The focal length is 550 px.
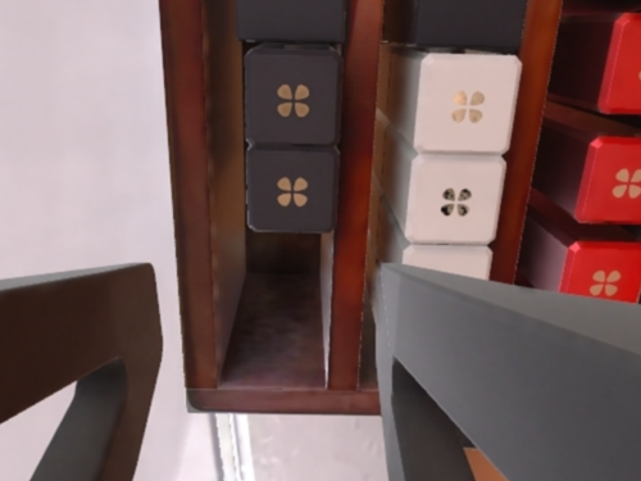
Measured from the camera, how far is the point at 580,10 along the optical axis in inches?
5.50

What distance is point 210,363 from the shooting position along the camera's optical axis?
0.474 feet

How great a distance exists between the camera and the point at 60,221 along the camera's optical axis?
30.1cm

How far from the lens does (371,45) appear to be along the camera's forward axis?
0.117 metres

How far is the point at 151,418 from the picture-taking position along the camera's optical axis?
0.328m

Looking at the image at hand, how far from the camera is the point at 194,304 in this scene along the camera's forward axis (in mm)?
138

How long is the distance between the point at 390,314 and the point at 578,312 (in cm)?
3.5

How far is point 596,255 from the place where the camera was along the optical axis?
5.16 inches

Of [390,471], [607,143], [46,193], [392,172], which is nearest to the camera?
[390,471]

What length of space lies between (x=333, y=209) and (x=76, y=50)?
0.241m

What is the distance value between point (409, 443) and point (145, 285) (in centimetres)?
3.7

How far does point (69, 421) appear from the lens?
0.060 metres

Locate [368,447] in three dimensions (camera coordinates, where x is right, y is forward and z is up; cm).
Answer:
(3.1, 35.6, -13.4)

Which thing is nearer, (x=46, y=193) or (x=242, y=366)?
(x=242, y=366)

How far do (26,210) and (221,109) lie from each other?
0.664 ft

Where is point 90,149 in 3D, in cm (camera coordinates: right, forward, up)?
(-12.9, 30.4, 5.1)

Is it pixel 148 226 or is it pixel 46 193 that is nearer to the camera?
pixel 46 193

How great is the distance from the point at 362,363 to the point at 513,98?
0.084 m

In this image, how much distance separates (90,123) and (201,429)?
0.638 ft

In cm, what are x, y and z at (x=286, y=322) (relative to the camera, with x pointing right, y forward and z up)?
(-1.1, 18.1, -2.7)

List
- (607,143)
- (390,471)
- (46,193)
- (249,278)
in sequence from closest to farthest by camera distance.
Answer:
(390,471), (607,143), (249,278), (46,193)

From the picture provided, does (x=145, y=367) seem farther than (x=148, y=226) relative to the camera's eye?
No

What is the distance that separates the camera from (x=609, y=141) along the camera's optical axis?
122 mm
